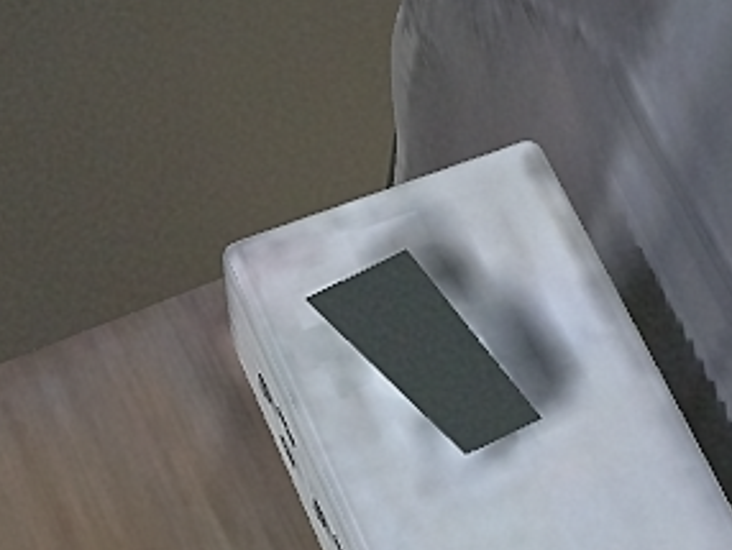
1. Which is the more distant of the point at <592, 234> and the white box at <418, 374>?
point at <592, 234>
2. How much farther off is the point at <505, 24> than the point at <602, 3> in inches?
2.7
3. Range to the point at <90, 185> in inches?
56.8
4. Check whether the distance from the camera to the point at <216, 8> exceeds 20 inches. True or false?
true
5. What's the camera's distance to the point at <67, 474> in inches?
16.3
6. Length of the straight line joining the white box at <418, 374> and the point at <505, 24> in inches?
6.0
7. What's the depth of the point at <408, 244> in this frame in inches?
15.2
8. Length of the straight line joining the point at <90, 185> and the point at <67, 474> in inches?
41.1
